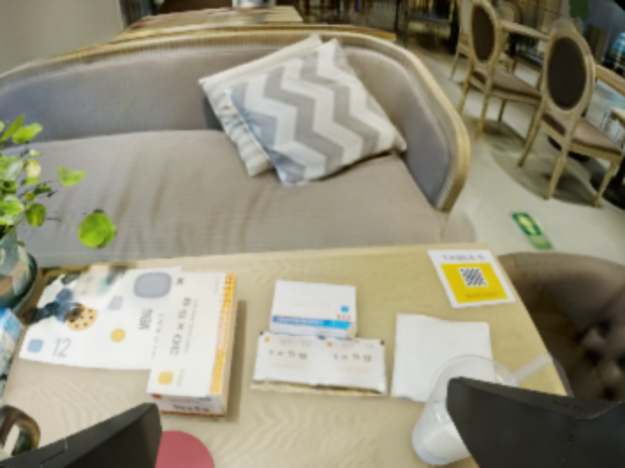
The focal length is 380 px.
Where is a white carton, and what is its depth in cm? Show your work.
Position in the image: (199, 308)
Edge pixels: (158, 339), (232, 346)
Apparent size = √((232 − 158)² + (346 − 339)²) = 74 px
Physical size ≈ 7.9 cm
Depth = focal length × physical size ÷ apparent size = 380 × 7.9 ÷ 74 = 40.6 cm
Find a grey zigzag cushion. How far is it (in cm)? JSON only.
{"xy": [326, 122], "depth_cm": 102.6}
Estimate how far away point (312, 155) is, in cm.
104.2
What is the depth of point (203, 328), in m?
0.41
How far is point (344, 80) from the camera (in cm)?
104.7
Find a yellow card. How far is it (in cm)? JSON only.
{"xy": [470, 266], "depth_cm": 52.6}
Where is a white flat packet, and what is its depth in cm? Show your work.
Position in the image: (314, 365)
Edge pixels: (255, 360), (385, 369)
Apparent size = √((385 − 255)² + (369 − 360)²) = 130 px
Physical size ≈ 14.9 cm
Depth = focal length × physical size ÷ apparent size = 380 × 14.9 ÷ 130 = 43.6 cm
